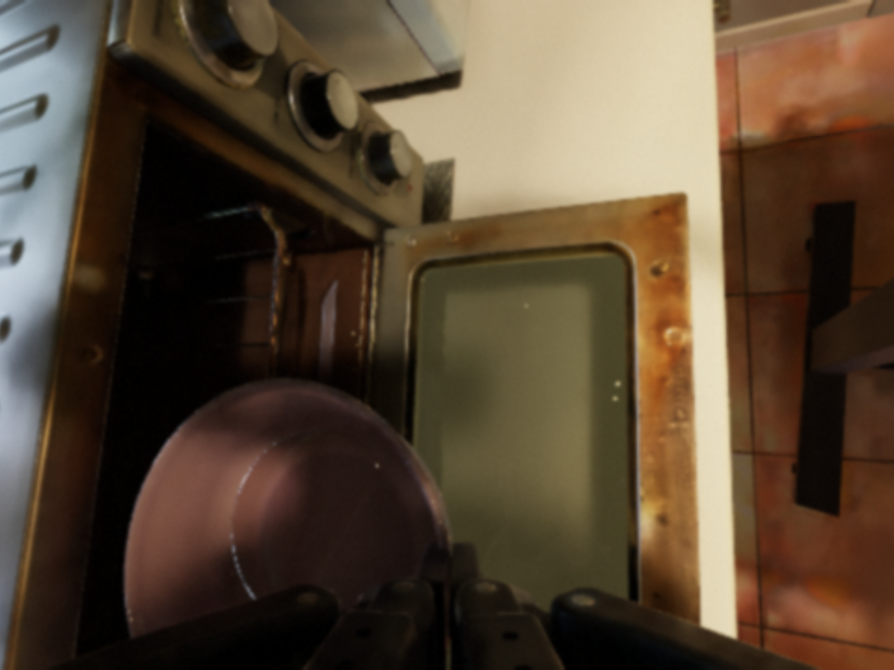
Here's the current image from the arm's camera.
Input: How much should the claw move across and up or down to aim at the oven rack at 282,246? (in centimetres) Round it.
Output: Correction is 9 cm left and 14 cm up.
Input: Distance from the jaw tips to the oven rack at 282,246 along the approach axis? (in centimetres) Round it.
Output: The oven rack at 282,246 is 11 cm ahead.
